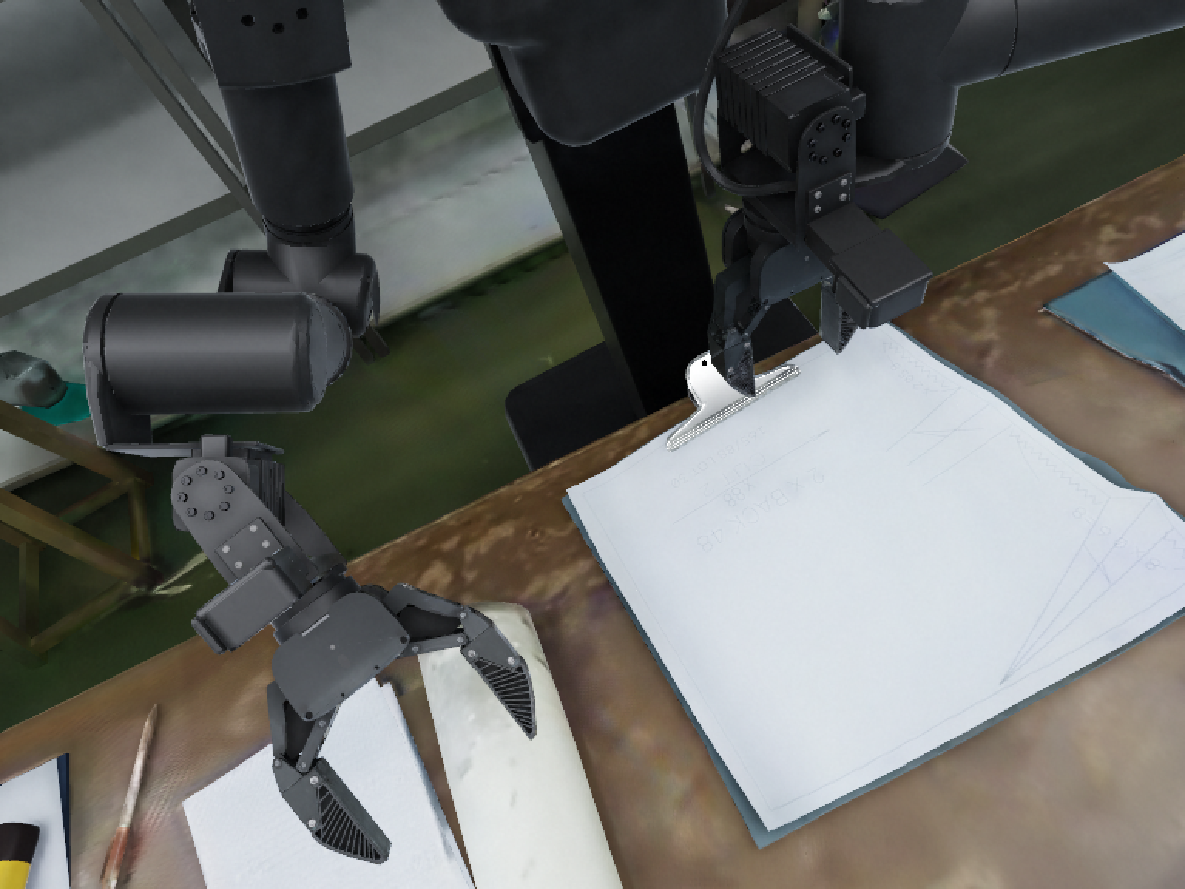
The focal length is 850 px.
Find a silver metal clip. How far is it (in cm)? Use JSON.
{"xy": [712, 394], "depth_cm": 79.5}
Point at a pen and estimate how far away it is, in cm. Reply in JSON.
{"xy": [153, 719], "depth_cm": 78.6}
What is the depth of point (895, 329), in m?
0.790
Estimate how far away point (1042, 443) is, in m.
0.696
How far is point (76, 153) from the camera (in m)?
1.935
